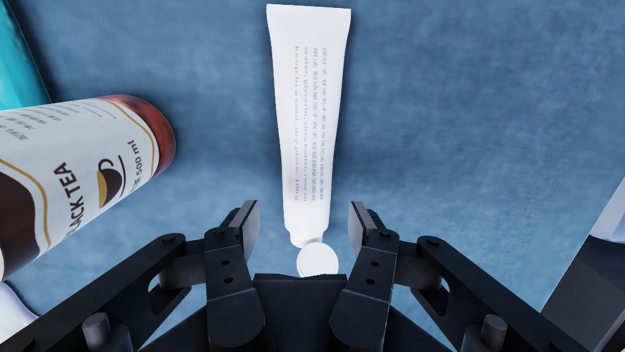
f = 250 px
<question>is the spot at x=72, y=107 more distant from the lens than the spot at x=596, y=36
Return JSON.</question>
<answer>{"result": false}</answer>
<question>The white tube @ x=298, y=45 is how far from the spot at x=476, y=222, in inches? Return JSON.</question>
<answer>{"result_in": 8.4}</answer>
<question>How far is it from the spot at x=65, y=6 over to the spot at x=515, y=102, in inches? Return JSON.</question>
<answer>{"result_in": 12.6}</answer>
